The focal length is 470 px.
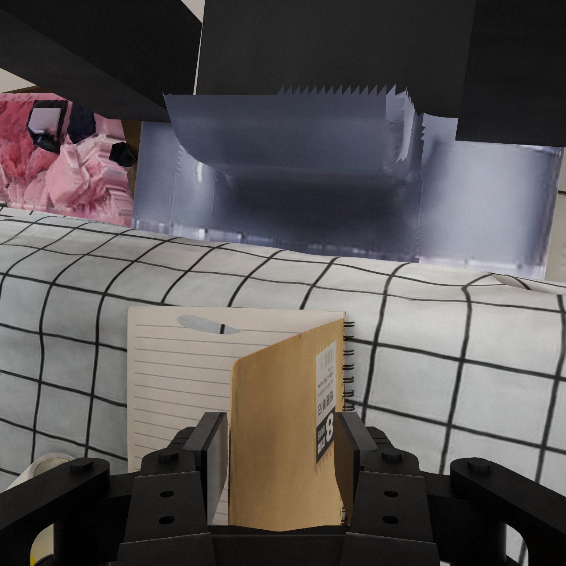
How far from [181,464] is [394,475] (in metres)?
0.05

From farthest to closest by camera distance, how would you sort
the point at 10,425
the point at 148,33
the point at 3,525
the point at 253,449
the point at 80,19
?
1. the point at 148,33
2. the point at 80,19
3. the point at 10,425
4. the point at 253,449
5. the point at 3,525

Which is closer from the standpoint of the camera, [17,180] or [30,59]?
[30,59]

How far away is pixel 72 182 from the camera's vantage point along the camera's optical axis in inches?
30.45

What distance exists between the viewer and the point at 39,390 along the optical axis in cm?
35.3

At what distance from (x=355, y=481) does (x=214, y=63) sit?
92.4 cm

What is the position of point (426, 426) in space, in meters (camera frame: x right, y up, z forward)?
(0.082, -0.082, 0.269)

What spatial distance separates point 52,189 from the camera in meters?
0.78

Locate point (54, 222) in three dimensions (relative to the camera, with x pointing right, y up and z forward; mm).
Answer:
(-207, 55, 430)

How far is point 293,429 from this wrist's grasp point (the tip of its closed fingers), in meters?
0.04

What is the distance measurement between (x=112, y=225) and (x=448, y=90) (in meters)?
0.61

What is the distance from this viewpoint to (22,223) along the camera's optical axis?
434 mm

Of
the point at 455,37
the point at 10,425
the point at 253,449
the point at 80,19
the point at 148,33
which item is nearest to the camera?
the point at 253,449

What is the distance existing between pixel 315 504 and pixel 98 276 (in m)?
0.22

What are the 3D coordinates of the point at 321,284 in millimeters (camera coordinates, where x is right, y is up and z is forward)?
(25, -1, 308)

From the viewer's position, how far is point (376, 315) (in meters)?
0.28

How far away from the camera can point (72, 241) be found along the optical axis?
15.67 inches

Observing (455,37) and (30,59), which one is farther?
(455,37)

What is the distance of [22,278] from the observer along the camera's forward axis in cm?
35.7

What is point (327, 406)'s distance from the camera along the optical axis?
24.5 centimetres

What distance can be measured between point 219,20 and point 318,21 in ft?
0.64

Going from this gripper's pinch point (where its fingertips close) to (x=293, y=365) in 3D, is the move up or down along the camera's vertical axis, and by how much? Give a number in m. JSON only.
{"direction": "up", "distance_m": 0.019}

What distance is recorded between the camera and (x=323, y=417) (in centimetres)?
23.7

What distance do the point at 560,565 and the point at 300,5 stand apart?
94.3 centimetres

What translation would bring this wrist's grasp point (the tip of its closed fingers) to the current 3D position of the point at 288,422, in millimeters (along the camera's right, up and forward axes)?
(3, -3, 38)

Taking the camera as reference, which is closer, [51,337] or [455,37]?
[51,337]

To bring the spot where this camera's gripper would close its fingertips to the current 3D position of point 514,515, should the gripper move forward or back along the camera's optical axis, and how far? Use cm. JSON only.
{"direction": "back", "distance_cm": 6.2}
